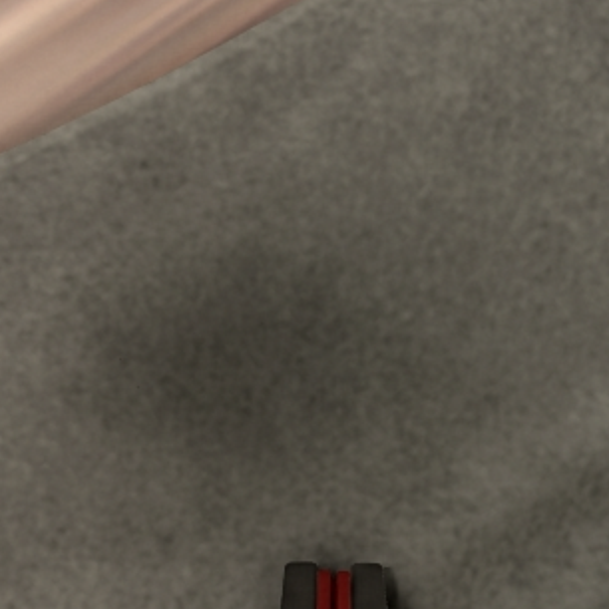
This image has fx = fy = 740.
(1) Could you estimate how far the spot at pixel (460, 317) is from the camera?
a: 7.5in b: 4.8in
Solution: b
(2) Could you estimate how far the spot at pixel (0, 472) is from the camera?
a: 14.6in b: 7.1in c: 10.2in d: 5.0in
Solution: d
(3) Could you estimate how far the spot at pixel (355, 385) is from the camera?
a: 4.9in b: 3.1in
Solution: a
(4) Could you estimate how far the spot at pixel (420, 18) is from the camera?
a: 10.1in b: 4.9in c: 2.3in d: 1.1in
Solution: b
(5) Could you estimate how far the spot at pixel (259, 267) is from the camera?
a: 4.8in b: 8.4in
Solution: a
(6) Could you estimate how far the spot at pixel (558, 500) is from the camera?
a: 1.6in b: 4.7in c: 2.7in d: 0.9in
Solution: b
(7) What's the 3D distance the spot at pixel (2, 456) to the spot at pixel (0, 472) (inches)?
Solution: 0.1in.
